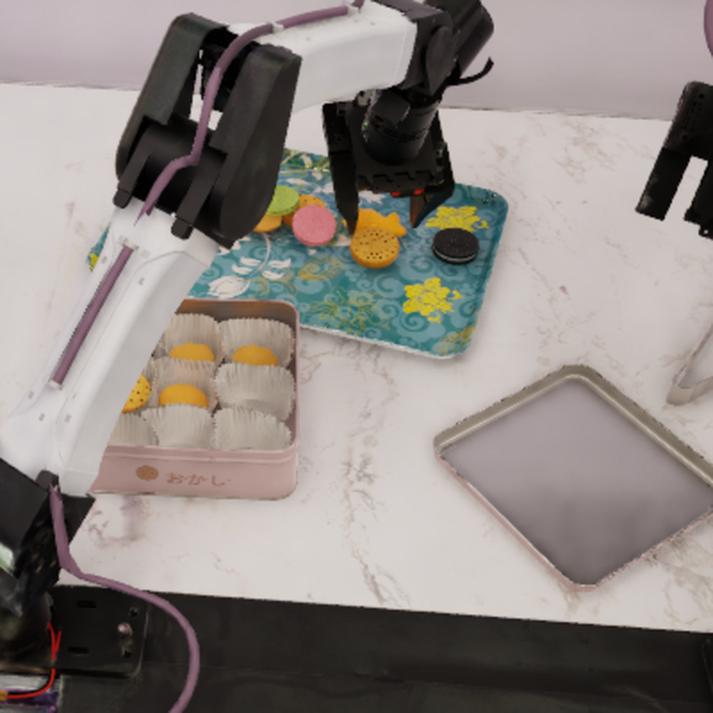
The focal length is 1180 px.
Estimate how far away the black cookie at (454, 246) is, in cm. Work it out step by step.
Actual size: about 4.7 cm
Endpoints: (431, 246), (479, 246)
Apparent size = 479 - 431 = 48 px
Distance = focal length * actual size / apparent size = 1180 * 4.7 / 48 = 115.5 cm
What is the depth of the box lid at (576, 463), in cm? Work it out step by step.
Actual size: about 18.5 cm
Endpoints: (509, 395), (661, 548)
Apparent size = sqrt((661 - 509)^2 + (548 - 395)^2) = 216 px
Distance = focal length * actual size / apparent size = 1180 * 18.5 / 216 = 101.1 cm
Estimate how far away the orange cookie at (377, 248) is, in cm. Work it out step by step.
Actual size: about 4.8 cm
Endpoints: (351, 240), (397, 255)
Apparent size = sqrt((397 - 351)^2 + (255 - 240)^2) = 48 px
Distance = focal length * actual size / apparent size = 1180 * 4.8 / 48 = 118.0 cm
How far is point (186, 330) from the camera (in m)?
1.08
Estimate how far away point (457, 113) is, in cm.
138.6
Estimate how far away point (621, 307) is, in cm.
114.4
